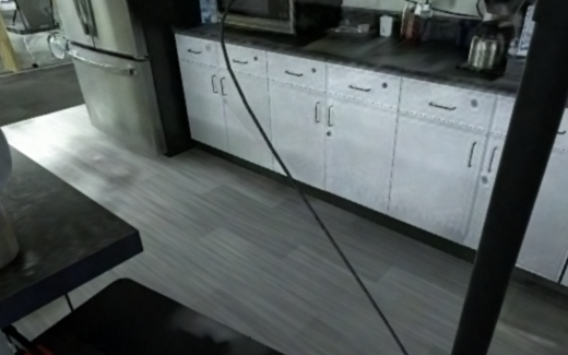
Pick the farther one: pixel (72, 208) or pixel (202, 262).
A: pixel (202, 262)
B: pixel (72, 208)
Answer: A
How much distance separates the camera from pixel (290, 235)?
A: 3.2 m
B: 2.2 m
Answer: B
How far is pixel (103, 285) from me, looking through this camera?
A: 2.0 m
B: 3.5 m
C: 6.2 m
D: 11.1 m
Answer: A
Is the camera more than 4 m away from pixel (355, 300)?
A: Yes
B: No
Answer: B
